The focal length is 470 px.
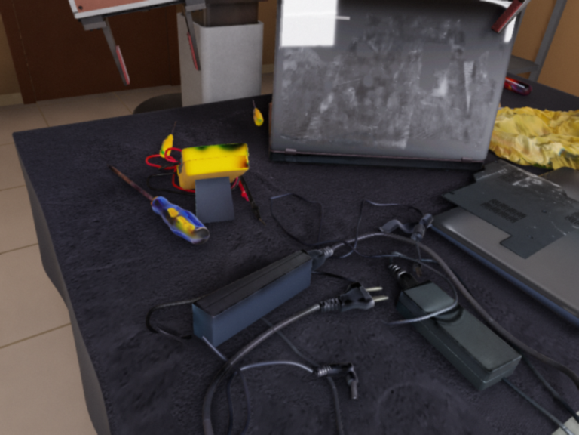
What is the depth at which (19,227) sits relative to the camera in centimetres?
177.5

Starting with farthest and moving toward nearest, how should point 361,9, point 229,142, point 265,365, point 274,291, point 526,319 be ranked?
point 229,142 > point 361,9 > point 526,319 > point 274,291 > point 265,365

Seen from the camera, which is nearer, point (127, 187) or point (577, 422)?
point (577, 422)

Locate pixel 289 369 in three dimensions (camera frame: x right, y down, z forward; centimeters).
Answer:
(0.0, 13.4, 41.3)

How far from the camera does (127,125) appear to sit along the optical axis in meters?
0.806

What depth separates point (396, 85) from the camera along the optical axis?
67.7 centimetres

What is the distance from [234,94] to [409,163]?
44.9 centimetres

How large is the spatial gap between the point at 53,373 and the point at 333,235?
105.1 cm

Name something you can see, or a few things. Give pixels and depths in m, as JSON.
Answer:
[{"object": "long power adapter", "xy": [256, 297], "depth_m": 0.436}, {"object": "short power adapter", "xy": [457, 341], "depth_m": 0.420}, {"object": "multimeter", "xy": [225, 159], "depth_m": 0.535}, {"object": "silver laptop", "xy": [549, 271], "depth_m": 0.524}]

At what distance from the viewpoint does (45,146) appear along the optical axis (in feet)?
2.374

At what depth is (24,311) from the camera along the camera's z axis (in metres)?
1.436

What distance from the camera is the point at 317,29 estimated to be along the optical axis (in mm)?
641

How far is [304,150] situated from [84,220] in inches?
12.80

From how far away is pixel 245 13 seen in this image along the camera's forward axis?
935 mm

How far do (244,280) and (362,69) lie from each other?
37.7 centimetres

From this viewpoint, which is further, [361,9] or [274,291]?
[361,9]

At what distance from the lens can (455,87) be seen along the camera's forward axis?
68.2cm

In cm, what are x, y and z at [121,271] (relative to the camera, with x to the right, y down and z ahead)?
(-18.0, 5.8, 50.2)
